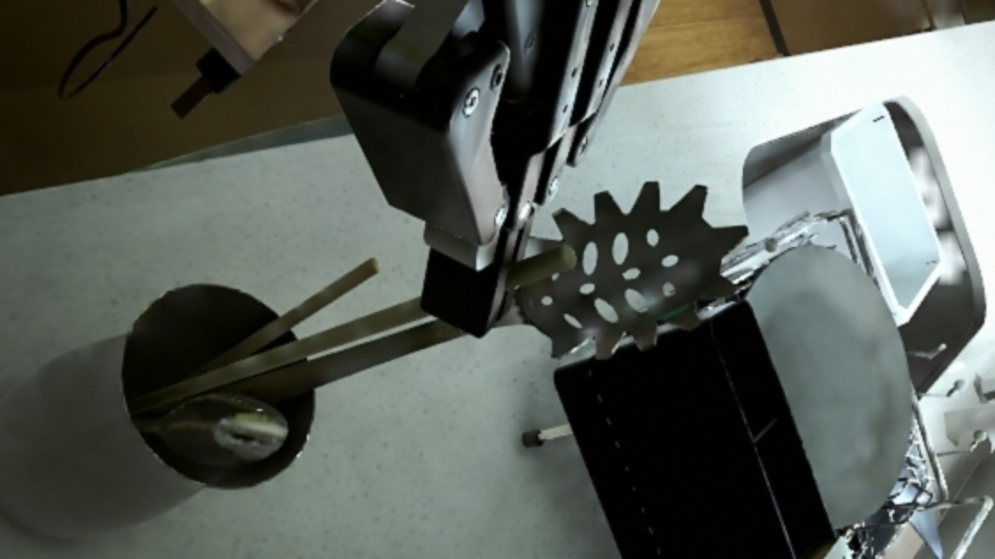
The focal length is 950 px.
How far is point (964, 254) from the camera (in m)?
1.622
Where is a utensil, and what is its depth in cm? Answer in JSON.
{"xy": [244, 367], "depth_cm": 33.5}
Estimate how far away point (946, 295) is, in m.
1.647
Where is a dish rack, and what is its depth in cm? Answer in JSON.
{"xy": [916, 505], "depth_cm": 85.1}
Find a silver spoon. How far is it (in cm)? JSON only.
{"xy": [198, 436], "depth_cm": 38.1}
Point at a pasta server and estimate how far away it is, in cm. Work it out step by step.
Position in the image: (694, 263)
Edges: (601, 192), (636, 343)
Size in the image = sqrt((636 - 601)^2 + (343 - 192)^2) = 155 px
Real size ≈ 5.9 cm
Depth = focal length * real size / size in the image = 950 * 5.9 / 155 = 36.2 cm
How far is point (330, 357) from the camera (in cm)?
38.4
